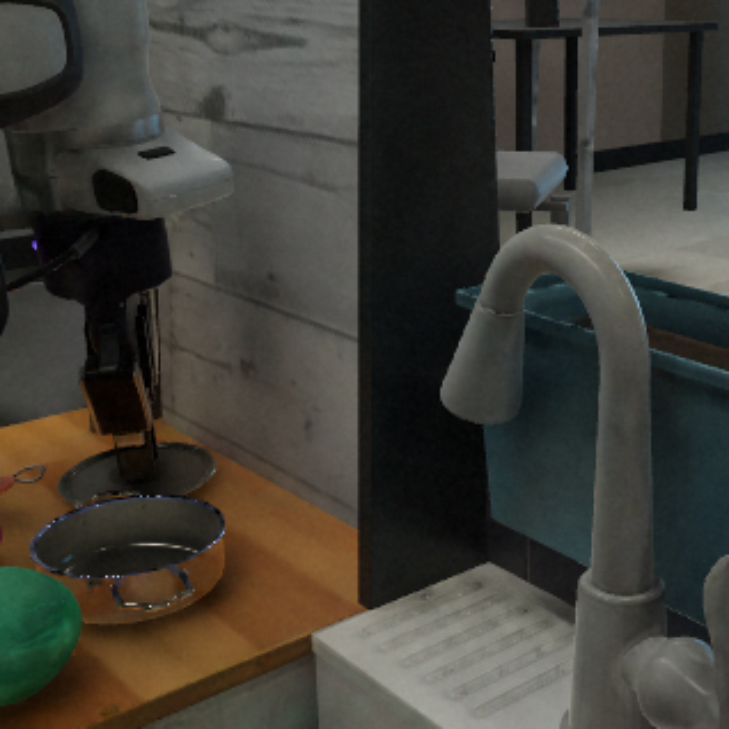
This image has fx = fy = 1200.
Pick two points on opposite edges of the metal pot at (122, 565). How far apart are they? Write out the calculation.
Physical size ~ 9.6 cm
Opposite edges: (30, 557), (224, 557)
Size in the image = 224 - 30 = 194 px
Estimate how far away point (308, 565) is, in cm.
67.4
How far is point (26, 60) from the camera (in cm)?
60.6
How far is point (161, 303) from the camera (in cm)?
86.8
